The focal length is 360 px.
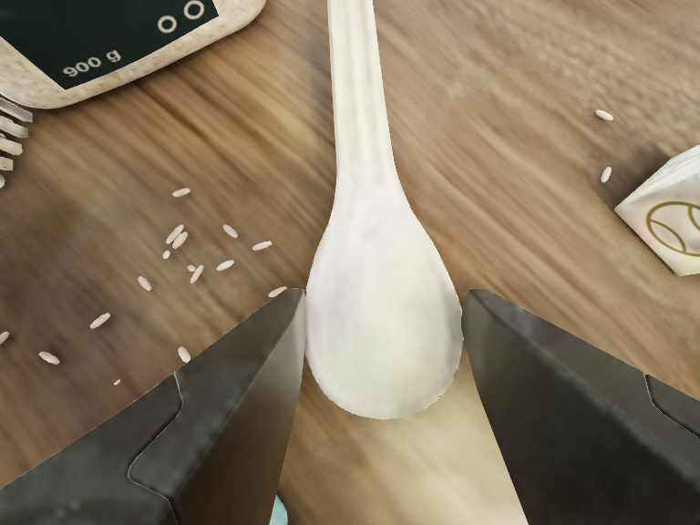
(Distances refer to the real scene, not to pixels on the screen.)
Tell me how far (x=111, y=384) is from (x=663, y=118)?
0.206m

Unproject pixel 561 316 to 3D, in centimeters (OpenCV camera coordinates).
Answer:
(6.8, 1.7, 11.5)

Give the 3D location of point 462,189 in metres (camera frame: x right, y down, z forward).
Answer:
(0.038, -0.025, 0.122)

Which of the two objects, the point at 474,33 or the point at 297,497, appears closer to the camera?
the point at 297,497

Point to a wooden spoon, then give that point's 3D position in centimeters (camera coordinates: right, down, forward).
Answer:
(359,313), at (0.2, 1.2, 8.5)

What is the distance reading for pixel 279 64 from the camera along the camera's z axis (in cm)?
13.0

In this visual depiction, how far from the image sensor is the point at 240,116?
126mm

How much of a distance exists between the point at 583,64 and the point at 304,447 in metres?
0.164

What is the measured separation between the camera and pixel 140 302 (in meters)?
0.115

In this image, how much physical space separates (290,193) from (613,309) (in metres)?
0.113

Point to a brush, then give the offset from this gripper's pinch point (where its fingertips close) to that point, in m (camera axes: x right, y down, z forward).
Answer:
(7, 108), offset (-0.115, -0.060, 0.033)

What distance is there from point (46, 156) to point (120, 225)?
0.037 metres

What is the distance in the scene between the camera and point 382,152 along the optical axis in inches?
3.55

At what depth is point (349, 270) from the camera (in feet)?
0.283

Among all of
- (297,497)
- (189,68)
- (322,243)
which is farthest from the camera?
(189,68)

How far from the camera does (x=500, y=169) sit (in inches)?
4.87

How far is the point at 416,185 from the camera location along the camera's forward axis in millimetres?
122

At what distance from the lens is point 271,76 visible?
0.129 m

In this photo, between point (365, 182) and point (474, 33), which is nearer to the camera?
point (365, 182)
